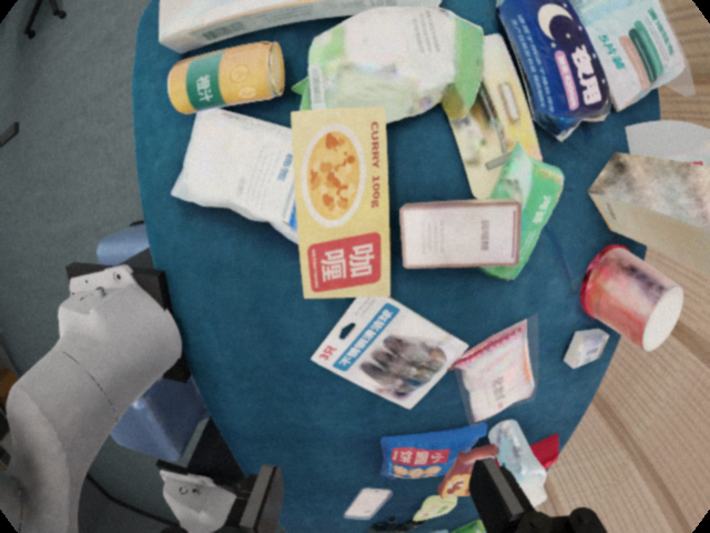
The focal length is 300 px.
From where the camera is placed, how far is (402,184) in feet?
0.930

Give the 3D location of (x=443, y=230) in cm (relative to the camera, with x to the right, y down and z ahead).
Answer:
(8.1, -3.3, 26.2)

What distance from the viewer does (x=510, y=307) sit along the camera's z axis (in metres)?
0.334

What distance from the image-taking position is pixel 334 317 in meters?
0.337

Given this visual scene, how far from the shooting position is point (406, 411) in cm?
39.6

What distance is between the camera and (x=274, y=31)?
0.224 meters

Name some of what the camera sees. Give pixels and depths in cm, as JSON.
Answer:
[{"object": "blue cookie bag", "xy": [416, 449], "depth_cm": 39.8}, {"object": "clear phone case package", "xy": [362, 504], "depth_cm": 50.2}]

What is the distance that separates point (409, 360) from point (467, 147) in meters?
0.245

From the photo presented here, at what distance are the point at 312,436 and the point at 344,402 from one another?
4.06 inches

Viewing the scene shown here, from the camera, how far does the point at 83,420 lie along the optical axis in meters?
0.162

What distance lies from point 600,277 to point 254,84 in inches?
17.41

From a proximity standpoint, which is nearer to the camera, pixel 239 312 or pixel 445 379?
pixel 239 312

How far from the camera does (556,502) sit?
893 millimetres

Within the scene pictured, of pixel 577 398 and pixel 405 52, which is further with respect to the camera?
pixel 577 398

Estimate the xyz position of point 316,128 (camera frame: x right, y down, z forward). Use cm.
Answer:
(-2.9, -10.3, 20.4)

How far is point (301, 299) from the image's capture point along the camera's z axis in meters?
0.328

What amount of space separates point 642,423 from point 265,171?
4.927 ft
